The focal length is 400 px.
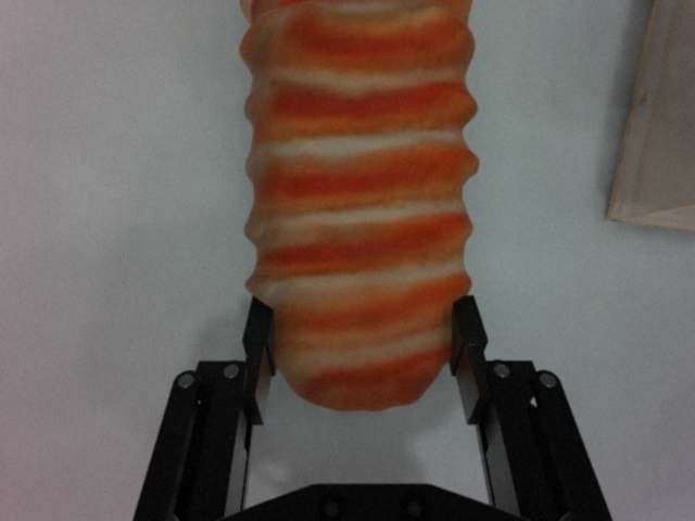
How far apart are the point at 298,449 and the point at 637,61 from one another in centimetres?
20.5

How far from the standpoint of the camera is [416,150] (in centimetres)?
10.1

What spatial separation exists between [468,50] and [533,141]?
0.062 m

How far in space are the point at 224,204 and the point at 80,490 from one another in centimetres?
14.0

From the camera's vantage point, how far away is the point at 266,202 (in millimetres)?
109

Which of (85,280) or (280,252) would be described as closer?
(280,252)

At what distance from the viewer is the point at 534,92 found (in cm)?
15.3

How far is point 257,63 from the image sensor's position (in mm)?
107

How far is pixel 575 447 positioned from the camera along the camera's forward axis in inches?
3.27

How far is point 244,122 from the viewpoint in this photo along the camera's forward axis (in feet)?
0.507

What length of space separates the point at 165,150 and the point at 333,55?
8.8 centimetres

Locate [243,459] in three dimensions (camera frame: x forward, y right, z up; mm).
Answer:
(93, -24, -46)

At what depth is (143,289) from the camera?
16.3 cm

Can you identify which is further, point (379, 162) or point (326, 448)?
point (326, 448)

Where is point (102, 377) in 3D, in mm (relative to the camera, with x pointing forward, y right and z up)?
(167, -102, -49)

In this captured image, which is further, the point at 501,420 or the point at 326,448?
the point at 326,448

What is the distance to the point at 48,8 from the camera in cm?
15.0
